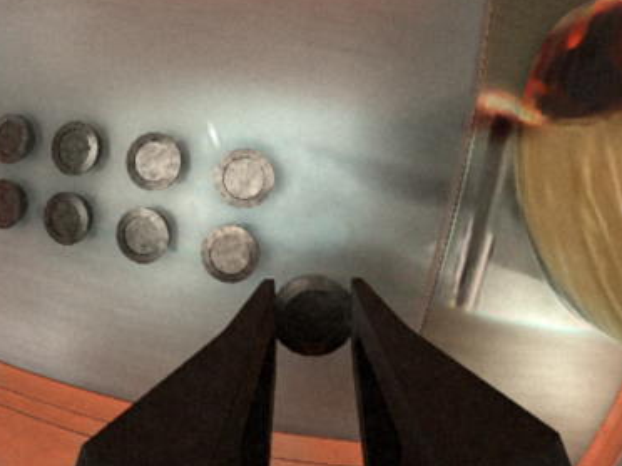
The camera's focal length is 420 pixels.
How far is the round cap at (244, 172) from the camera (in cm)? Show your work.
Actual size ≈ 2.3 cm
Opposite edges: (244, 149), (244, 208)
Size in the image = 208 - 149 = 59 px
Distance from the camera = focal length × actual size / size in the image = 420 × 2.3 / 59 = 16.4 cm
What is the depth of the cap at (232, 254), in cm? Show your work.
Actual size ≈ 2.4 cm
Opposite edges: (200, 254), (259, 254)
Size in the image = 259 - 200 = 59 px
Distance from the camera = focal length × actual size / size in the image = 420 × 2.4 / 59 = 17.1 cm
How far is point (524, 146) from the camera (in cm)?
15.8
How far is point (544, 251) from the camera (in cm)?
16.2
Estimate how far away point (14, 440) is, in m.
0.149
